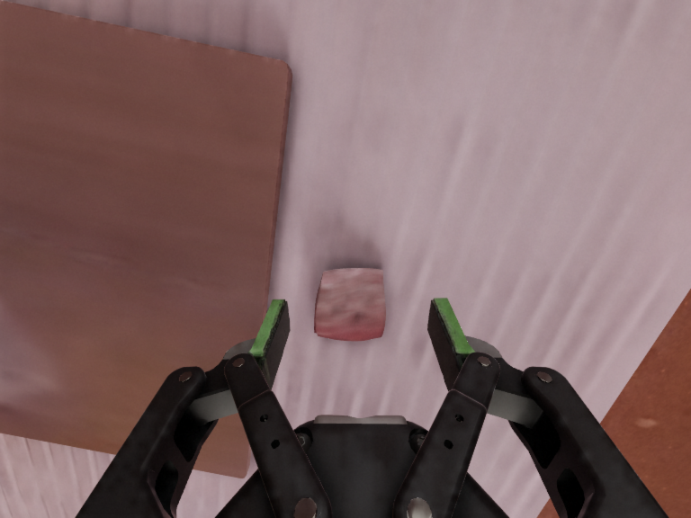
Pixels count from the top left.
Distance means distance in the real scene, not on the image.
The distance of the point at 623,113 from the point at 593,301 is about 0.125 meters.
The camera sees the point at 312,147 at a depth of 0.169 meters.
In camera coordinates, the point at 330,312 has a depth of 0.183 meters.
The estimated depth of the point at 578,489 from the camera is 0.080 meters.
